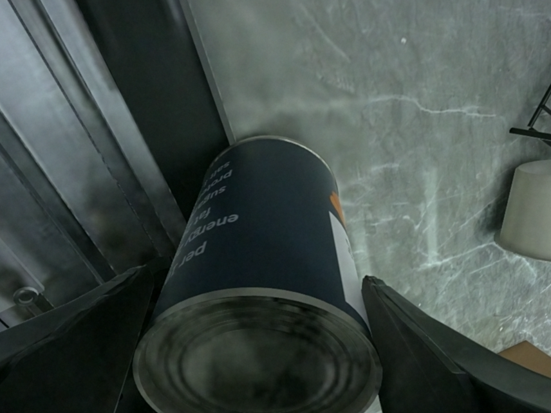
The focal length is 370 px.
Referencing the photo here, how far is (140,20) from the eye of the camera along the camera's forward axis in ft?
0.515

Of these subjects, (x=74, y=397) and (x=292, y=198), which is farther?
(x=292, y=198)

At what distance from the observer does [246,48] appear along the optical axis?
0.171m

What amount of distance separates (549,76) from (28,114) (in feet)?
1.169

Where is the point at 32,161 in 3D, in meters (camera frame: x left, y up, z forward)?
(0.099, 0.019, 0.152)

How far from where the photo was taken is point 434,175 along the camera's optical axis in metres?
0.276

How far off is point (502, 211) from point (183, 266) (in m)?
0.337

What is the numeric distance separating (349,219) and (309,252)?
0.143 m

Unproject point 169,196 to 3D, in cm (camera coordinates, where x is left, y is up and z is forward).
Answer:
(5.0, 0.5, 17.8)

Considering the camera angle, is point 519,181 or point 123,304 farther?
point 519,181

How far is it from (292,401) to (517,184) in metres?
0.285

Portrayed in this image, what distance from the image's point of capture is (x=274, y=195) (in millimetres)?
135

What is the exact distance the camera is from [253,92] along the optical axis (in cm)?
18.1

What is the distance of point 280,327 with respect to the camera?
4.04 inches

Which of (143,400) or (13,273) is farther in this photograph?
(143,400)

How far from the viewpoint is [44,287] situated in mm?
166

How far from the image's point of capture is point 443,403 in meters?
0.078
